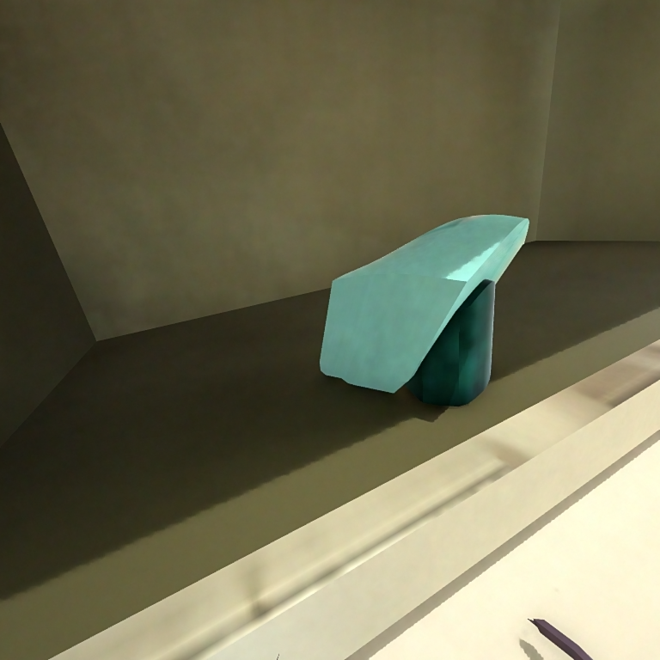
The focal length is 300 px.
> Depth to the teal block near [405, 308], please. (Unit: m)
~0.206 m.
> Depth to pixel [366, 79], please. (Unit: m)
~0.631 m.
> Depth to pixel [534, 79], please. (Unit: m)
~0.814 m.
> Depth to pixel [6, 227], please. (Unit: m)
~0.377 m.
